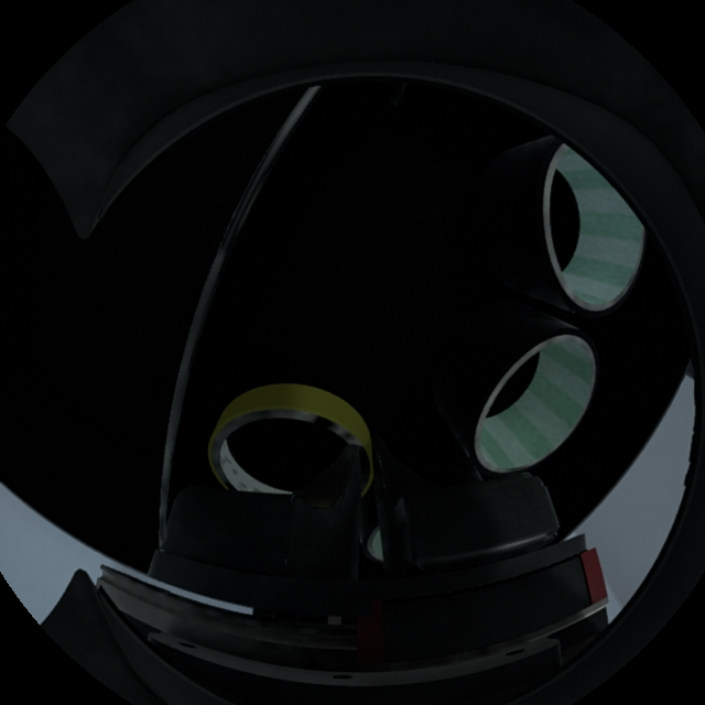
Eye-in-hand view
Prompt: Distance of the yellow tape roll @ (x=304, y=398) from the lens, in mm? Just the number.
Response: 122

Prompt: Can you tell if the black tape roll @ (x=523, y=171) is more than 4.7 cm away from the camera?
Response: Yes

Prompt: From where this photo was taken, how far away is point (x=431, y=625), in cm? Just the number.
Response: 2.0

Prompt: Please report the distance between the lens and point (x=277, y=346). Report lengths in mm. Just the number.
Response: 140

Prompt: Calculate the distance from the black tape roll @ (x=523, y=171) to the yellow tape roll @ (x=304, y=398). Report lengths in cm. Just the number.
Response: 13.3

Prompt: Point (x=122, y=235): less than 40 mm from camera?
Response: No

